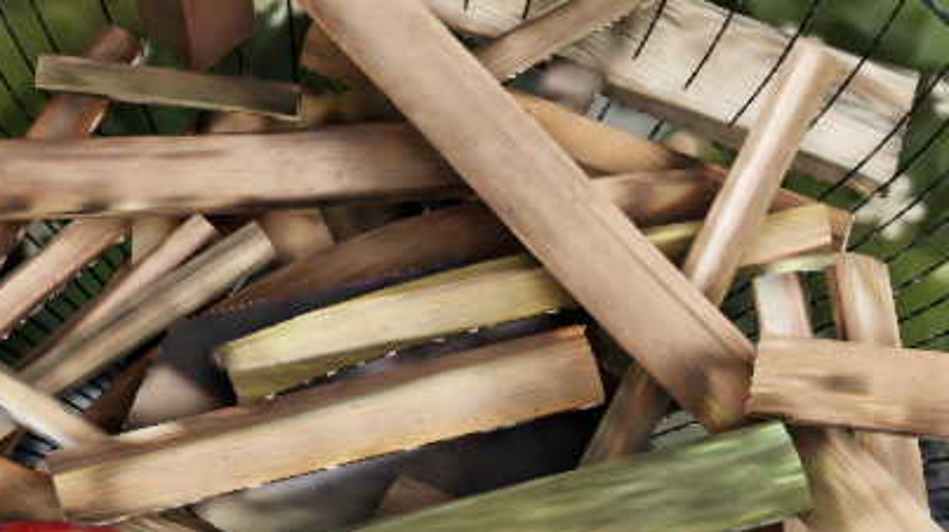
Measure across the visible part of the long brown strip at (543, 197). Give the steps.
Physical span: about 3.0 cm
Edge pixels: (511, 229), (576, 166)
Apparent span = sqrt((576 - 511)^2 + (229 - 166)^2) = 91 px
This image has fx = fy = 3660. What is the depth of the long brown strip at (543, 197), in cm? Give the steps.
Distance from the camera = focal length * physical span / apparent span = 3660 * 3.0 / 91 = 120.7 cm
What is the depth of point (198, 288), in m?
1.18
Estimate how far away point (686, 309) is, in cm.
113.0
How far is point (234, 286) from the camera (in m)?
1.19
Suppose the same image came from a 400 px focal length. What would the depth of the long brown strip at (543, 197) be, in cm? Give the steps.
Distance from the camera = focal length * physical span / apparent span = 400 * 3.0 / 91 = 13.2 cm
